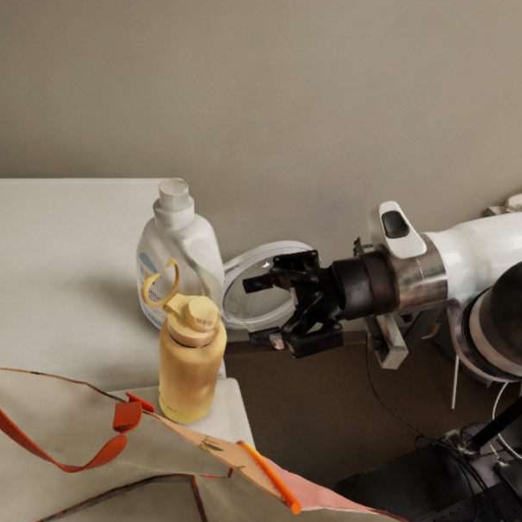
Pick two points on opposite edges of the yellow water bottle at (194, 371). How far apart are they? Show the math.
Actual size ≈ 8.5 cm
Edge pixels: (159, 369), (218, 373)
Size in pixels = √((218 − 159)² + (373 − 369)²) = 59 px
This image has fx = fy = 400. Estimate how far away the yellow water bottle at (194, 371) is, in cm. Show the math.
Depth = focal length × actual size / size in pixels = 400 × 8.5 / 59 = 57.6 cm
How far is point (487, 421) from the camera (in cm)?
110.9
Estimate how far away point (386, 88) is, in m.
1.254
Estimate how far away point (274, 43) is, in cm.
110.8
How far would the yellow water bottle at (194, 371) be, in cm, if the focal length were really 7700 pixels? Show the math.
Depth = focal length × actual size / size in pixels = 7700 × 8.5 / 59 = 1109.3 cm
